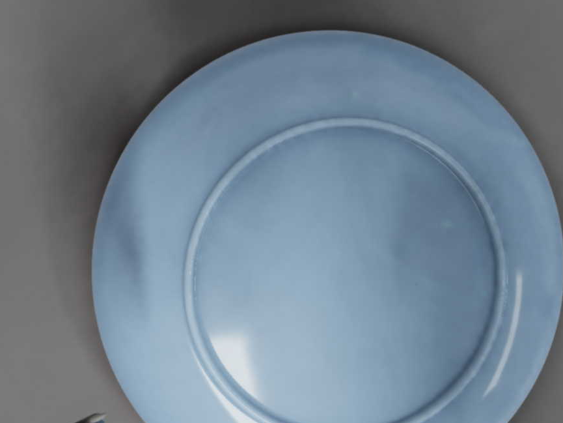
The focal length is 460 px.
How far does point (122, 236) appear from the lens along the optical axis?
162mm

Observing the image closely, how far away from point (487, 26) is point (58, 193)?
0.647 feet

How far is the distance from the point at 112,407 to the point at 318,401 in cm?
9.7

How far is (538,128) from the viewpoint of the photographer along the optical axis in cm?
19.9

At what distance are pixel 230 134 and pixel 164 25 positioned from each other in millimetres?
68

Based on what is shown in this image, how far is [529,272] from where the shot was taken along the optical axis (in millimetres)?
170

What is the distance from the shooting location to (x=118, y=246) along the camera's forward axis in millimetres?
163

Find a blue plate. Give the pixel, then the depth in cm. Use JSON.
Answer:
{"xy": [395, 262], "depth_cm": 16.7}

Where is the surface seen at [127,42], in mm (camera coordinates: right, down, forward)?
(-64, -70, 194)

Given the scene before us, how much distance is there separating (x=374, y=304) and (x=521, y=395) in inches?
2.84

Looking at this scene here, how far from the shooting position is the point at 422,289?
168 millimetres

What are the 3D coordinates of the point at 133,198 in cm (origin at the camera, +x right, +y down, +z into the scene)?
(-5.2, -0.5, 16.2)

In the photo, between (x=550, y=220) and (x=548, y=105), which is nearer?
(x=550, y=220)

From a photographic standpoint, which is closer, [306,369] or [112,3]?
[306,369]

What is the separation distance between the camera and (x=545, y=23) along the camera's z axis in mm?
197

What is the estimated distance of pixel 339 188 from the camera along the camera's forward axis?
0.164 meters

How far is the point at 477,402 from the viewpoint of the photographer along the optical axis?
0.171 metres
